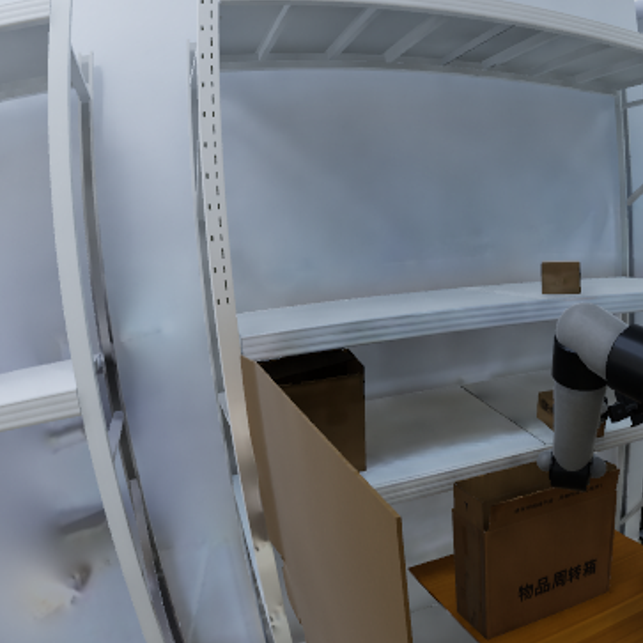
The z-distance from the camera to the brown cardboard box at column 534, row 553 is 43.1 inches.
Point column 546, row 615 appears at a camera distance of 44.3 inches.
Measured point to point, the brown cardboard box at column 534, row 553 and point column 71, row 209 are 44.7 inches apart.
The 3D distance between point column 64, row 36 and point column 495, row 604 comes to 56.1 inches.
